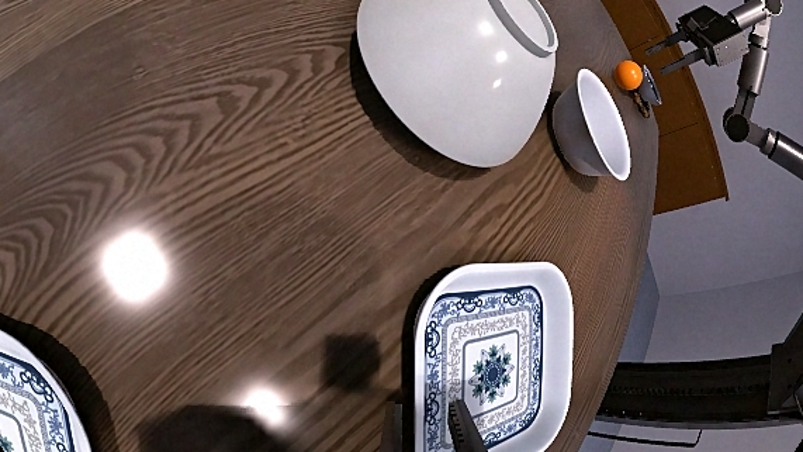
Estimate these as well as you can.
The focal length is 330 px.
With respect to the gripper tips, the lateral displacement of the medium white bowl at [595, 113] is 8 inches right.
The distance from the fingertips to the point at [426, 279] is 3 inches.
Centering the tool tip on the point at [378, 169] calls for a sideways translation of 1 inch left.
Relative to where the gripper currently aims, the point at [450, 209] lies 1 inch right and 4 inches up.
Moving straight along its axis, the tool tip reaches the level of the medium white bowl at [595, 113] after 7 inches.
